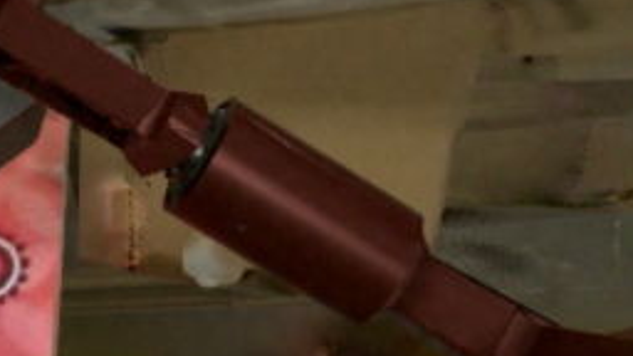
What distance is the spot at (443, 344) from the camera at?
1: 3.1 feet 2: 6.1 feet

1

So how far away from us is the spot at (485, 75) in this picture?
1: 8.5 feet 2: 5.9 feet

2

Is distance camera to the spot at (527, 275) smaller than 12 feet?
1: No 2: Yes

2

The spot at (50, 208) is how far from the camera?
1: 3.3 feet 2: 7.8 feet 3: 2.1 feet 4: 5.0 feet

4

